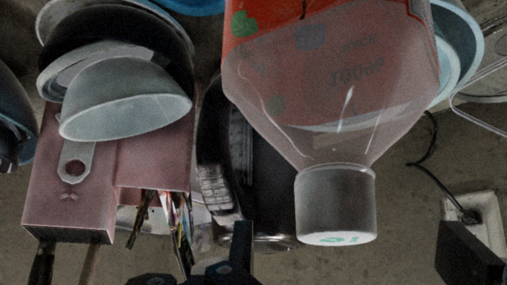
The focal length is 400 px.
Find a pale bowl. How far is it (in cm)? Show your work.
Position in the image: (94, 107)
Edges: (61, 108), (179, 85)
Span in the image = sqrt((179 - 61)^2 + (108 - 85)^2) = 120 px
Actual span: about 12.2 cm
Depth = focal length * actual span / span in the image = 400 * 12.2 / 120 = 40.7 cm
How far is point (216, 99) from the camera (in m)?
0.45
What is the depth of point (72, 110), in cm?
40.0
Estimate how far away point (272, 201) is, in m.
0.48
